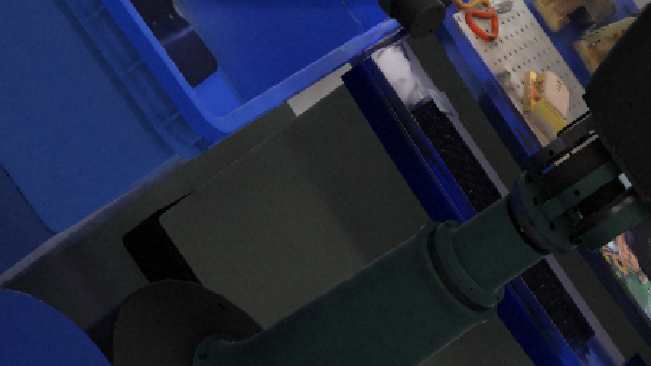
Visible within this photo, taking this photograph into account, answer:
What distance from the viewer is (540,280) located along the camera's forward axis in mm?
4326

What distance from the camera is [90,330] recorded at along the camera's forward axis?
413.9 centimetres

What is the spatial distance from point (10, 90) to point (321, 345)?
0.58 m

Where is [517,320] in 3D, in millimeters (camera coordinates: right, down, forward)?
(279, 200, 4226)

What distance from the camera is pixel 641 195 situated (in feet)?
12.64

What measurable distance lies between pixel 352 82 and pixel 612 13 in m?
0.72

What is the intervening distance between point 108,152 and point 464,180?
705 mm

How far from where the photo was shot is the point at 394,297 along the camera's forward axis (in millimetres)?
4008

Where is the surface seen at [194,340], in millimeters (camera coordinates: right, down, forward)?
(-190, 229, 4217)

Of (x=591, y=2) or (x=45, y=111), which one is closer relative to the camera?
(x=45, y=111)

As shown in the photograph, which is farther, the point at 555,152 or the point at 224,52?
the point at 224,52

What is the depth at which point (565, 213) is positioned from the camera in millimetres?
3964

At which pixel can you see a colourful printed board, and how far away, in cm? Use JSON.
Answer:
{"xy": [647, 296], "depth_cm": 434.7}

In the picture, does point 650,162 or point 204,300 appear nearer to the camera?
point 650,162

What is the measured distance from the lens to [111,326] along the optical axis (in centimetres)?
408.6

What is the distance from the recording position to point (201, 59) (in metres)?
4.44

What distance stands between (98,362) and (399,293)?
0.51 meters

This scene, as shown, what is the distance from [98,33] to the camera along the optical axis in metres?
3.77
